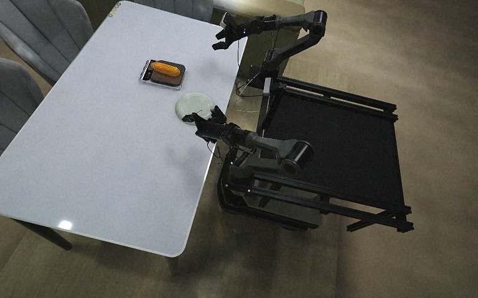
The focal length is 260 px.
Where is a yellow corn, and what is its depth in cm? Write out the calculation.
Location: (173, 72)
Edges: (151, 64), (179, 73)
Size in the image = √((179 − 151)² + (73 − 64)²) = 29 px
Physical size ≈ 13.7 cm
Depth = focal length × physical size ÷ size in the image = 260 × 13.7 ÷ 29 = 122.8 cm
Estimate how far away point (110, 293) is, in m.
1.468
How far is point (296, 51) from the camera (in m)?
1.177
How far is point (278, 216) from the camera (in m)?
1.660
